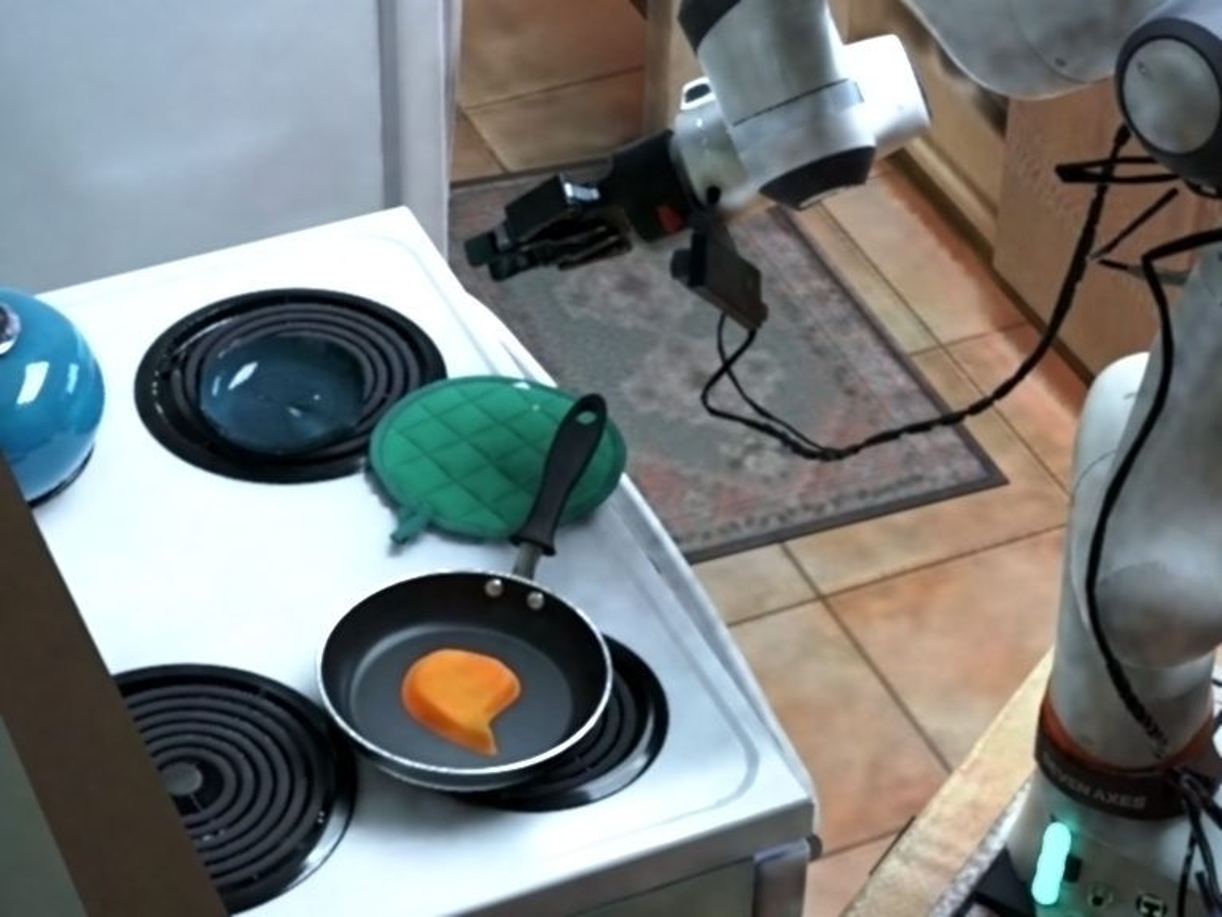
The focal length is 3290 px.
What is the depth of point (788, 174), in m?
2.262
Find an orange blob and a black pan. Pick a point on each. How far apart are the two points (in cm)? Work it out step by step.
Orange blob: at (455, 688), depth ≈ 229.7 cm
Black pan: at (544, 709), depth ≈ 230.5 cm
Gap in the image plane ≈ 6.4 cm
Depth gap = 230.5 − 229.7 = 0.8 cm
Distance = √(gap in the image plane² + depth gap²) = √(6.4² + 0.8²) = 6.4 cm
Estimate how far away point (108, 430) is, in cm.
254.5
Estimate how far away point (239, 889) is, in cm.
219.7
